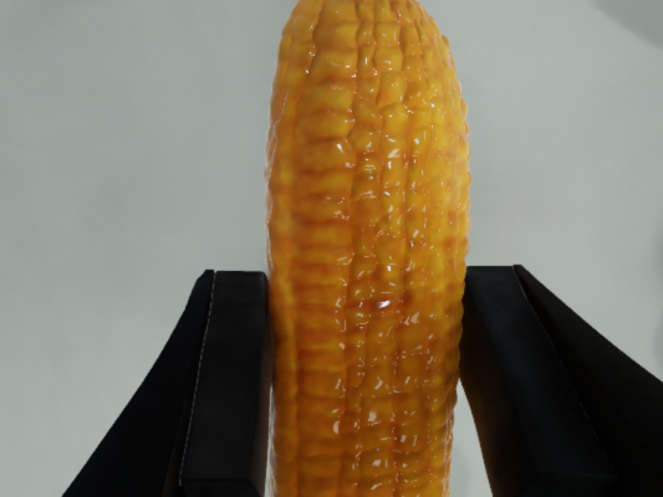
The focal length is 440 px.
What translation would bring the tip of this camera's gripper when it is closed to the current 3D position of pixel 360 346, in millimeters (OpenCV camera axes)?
(-2, 5, -21)

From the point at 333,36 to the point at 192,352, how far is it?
56 millimetres

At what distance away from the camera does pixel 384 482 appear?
0.259 ft

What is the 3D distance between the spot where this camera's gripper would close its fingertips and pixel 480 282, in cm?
2.5

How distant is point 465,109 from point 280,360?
56 millimetres

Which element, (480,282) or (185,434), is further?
(480,282)

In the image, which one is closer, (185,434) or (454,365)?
(185,434)

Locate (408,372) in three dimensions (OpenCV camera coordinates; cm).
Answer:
(1.3, 2.1, 7.8)

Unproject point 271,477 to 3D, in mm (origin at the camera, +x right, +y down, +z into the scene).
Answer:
(-12, 46, 88)

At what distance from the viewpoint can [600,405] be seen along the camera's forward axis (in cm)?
6.4

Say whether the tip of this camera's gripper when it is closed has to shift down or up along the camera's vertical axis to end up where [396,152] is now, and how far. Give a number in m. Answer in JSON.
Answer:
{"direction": "up", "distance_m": 0.027}

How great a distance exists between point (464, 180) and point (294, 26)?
40mm

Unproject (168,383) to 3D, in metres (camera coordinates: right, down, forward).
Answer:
(-0.024, 0.020, 0.065)

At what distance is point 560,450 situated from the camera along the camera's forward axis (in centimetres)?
6.1

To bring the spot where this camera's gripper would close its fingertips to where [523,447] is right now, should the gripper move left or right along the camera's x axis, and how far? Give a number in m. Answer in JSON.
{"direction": "right", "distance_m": 0.020}

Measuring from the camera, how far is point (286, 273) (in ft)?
0.25

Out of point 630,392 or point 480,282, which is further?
point 480,282

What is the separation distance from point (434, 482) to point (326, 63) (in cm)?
7.6

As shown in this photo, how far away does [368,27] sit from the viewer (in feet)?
0.23

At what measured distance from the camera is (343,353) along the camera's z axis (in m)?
0.08

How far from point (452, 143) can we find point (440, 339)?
34mm

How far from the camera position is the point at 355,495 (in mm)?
80

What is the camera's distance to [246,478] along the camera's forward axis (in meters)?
0.06

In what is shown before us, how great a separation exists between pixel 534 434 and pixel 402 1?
2.70 inches

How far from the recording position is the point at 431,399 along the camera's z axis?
80mm
